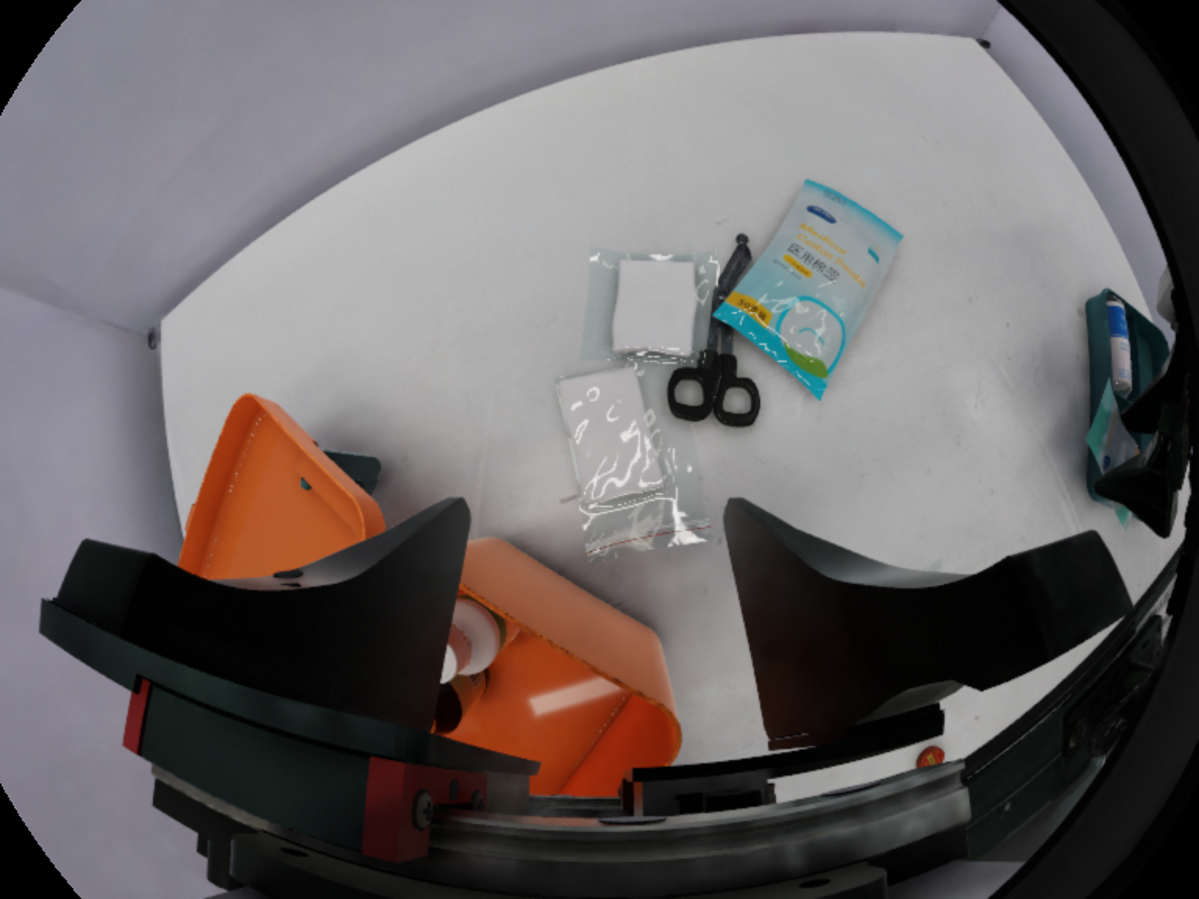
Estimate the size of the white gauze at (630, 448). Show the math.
Physical size ≈ 12.3 cm
Edge pixels: (613, 366), (651, 549)
Size in the image = √((651 - 613)² + (549 - 366)²) = 187 px
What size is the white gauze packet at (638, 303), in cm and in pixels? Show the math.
Physical size ≈ 8.9 cm
Edge pixels: (587, 300), (716, 310)
Size in the image = √((716 - 587)² + (310 - 300)²) = 129 px
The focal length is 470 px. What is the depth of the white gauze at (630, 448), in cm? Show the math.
Depth = focal length · physical size / size in the image = 470 · 12.3 / 187 = 30.9 cm
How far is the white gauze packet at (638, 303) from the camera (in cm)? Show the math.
Depth = focal length · physical size / size in the image = 470 · 8.9 / 129 = 32.4 cm
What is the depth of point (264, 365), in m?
0.35
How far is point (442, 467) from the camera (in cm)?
32.1
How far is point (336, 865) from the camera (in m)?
0.02
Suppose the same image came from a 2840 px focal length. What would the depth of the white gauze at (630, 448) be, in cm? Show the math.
Depth = focal length · physical size / size in the image = 2840 · 12.3 / 187 = 186.8 cm
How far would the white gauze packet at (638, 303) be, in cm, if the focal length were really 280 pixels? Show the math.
Depth = focal length · physical size / size in the image = 280 · 8.9 / 129 = 19.3 cm
